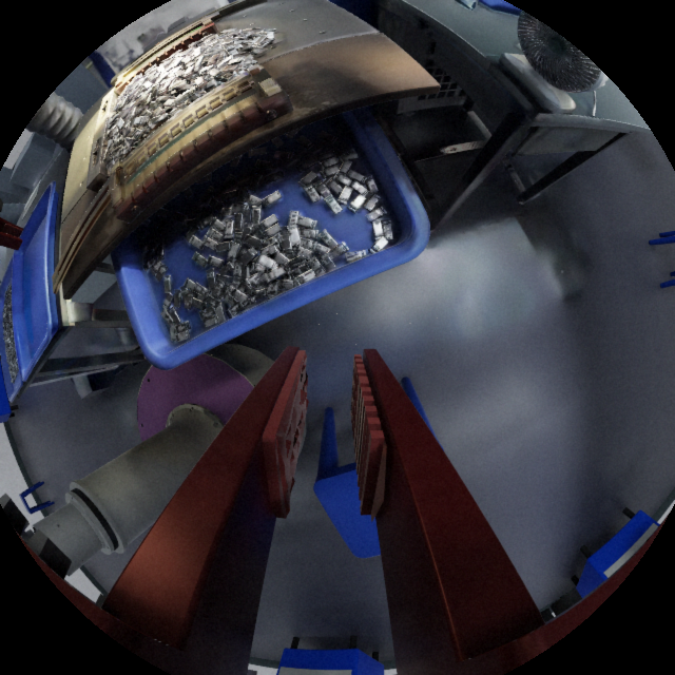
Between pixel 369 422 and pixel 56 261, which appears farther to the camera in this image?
pixel 56 261

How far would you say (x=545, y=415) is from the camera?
2.789 feet

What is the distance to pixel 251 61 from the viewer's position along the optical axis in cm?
12.0

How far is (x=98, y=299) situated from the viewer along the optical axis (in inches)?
40.53

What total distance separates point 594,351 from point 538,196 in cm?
77.7

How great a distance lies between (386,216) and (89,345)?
69.79 inches

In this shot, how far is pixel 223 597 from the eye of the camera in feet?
0.046

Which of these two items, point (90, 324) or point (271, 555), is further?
point (271, 555)

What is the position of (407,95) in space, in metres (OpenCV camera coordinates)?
(0.051, -0.176, 0.125)

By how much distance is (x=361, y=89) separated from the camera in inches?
4.78

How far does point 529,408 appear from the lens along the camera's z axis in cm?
85.7

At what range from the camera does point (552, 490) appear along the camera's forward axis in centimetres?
85.5

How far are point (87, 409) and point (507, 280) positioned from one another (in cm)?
243.6

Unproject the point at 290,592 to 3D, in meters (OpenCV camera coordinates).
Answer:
(-0.289, 1.566, 1.024)

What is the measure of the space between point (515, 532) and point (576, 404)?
75.8 cm

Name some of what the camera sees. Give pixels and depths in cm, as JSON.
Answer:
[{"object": "blue tray", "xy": [47, 315], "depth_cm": 20.3}, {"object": "flat brown plate", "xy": [397, 74], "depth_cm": 11.8}, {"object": "small metal connectors", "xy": [262, 288], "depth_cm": 20.7}, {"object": "blue bin", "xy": [368, 148], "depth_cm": 17.0}, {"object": "slotted tray", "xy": [180, 150], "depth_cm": 12.0}]

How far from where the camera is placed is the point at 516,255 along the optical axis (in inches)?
32.81

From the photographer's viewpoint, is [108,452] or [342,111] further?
[108,452]
